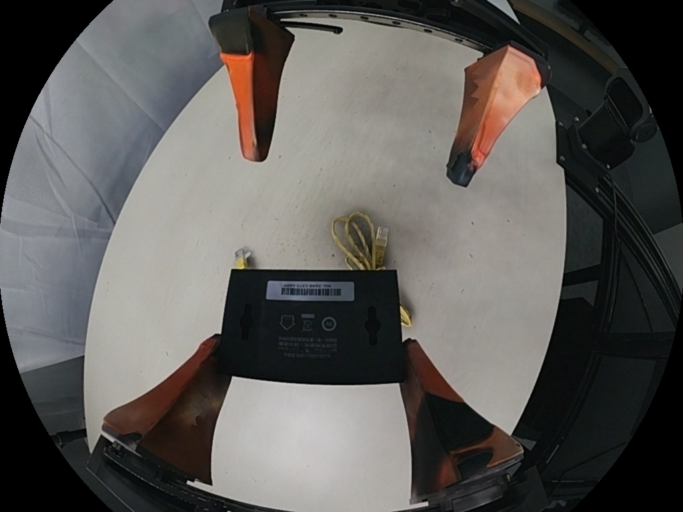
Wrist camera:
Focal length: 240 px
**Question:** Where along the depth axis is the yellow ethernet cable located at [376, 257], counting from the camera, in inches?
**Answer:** 9.0 in

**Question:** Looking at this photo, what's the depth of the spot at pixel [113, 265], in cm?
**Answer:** 27.3 cm

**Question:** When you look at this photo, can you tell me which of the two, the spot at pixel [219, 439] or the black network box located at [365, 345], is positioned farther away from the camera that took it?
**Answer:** The spot at pixel [219, 439]

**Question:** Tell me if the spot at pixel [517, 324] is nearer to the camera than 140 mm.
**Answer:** No

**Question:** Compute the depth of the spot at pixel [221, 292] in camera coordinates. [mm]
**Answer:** 247 mm

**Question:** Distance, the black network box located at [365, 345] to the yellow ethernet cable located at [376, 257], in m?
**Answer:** 0.141 m

